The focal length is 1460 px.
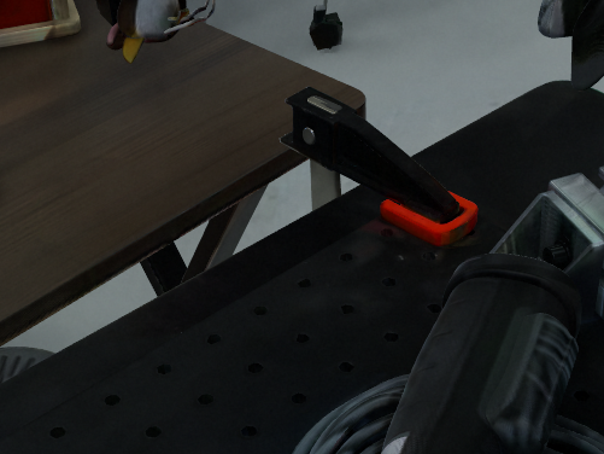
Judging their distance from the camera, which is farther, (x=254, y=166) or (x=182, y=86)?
(x=182, y=86)

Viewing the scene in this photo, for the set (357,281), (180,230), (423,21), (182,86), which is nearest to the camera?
(357,281)

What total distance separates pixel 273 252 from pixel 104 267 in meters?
0.14

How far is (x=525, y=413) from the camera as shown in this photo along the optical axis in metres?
0.46

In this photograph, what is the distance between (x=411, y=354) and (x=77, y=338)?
4.239ft

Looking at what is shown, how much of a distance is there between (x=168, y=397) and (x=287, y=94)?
0.37 m

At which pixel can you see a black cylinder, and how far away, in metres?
(482, 419), 0.466 metres

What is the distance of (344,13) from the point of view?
99.17 inches

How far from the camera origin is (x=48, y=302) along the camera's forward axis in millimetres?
744

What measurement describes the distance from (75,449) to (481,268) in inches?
6.48

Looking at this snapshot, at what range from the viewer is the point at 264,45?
2434 mm

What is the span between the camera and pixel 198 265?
41.70 inches

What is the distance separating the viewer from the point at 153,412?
0.55 metres

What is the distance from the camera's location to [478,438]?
1.501 ft

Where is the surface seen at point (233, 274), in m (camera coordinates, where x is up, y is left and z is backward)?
(-0.021, 0.030, -0.641)

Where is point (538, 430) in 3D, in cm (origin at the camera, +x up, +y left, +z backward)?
(-6.4, -7.5, -46.0)

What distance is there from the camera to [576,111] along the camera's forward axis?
2.434 feet

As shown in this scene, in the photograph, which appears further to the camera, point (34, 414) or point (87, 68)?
point (87, 68)
